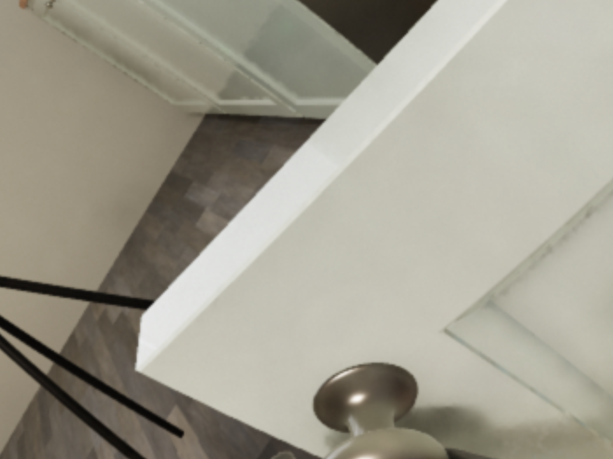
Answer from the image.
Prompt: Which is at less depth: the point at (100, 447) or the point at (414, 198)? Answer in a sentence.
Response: The point at (414, 198) is nearer.

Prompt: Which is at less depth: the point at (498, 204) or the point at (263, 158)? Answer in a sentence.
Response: The point at (498, 204) is nearer.

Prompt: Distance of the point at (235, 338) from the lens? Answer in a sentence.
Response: I'd say 14.2 cm.

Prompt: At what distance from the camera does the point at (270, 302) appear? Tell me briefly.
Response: Somewhere near 13.7 cm.

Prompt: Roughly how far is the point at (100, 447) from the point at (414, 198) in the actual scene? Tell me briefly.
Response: Close to 193.1 cm.

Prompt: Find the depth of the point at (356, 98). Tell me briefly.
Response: Roughly 12.9 cm from the viewpoint.

